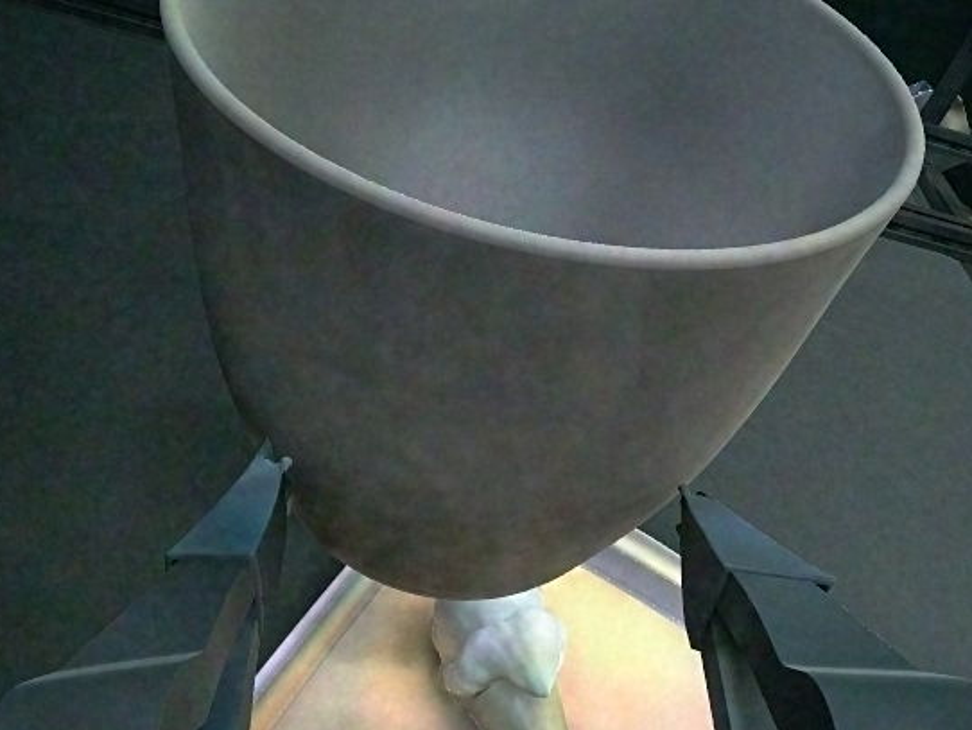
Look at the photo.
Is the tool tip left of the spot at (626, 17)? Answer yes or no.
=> Yes.
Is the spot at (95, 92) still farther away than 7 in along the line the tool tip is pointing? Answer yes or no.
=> Yes.
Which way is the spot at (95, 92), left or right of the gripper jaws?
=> Pretty sure it's left.
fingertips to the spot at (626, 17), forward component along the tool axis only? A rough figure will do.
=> Approx. 0.08 m.
